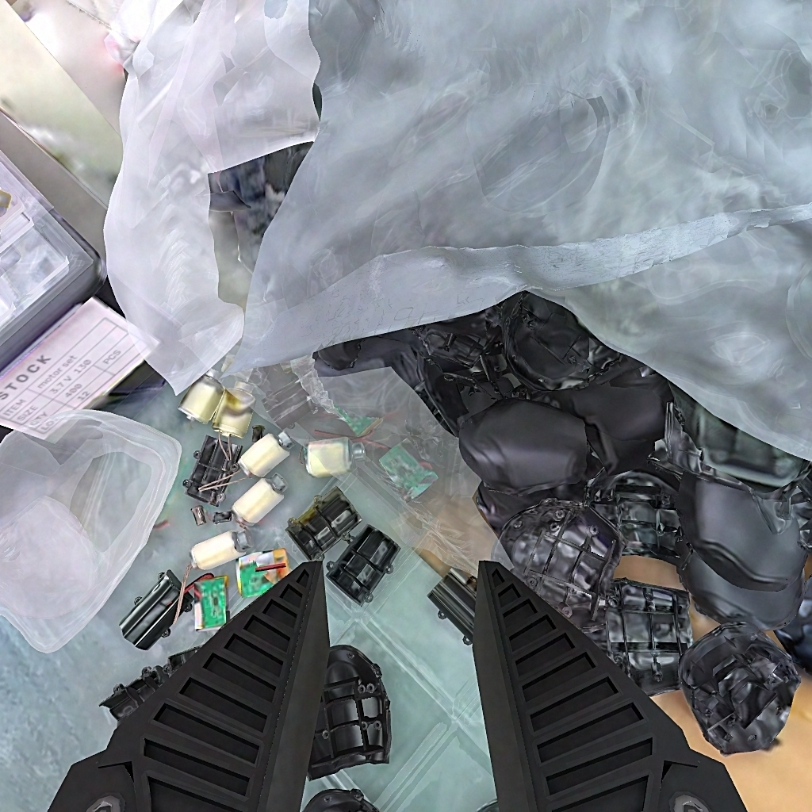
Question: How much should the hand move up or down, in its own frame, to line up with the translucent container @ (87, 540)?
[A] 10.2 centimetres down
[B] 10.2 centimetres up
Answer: [A]

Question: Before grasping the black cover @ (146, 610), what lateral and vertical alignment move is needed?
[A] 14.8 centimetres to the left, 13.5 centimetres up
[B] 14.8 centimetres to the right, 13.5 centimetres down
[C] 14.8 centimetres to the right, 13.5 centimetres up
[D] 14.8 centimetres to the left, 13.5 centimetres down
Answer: [D]

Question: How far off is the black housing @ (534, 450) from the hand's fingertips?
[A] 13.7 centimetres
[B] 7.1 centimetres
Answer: [A]

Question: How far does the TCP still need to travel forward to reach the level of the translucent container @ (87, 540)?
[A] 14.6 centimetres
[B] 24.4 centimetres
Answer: [A]

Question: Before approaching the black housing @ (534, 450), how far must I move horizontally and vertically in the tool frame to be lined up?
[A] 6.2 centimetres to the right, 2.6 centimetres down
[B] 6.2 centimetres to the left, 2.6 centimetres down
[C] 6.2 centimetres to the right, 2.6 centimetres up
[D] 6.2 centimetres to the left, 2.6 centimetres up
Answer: [A]

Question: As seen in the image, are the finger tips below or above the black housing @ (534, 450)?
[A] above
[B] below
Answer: [B]

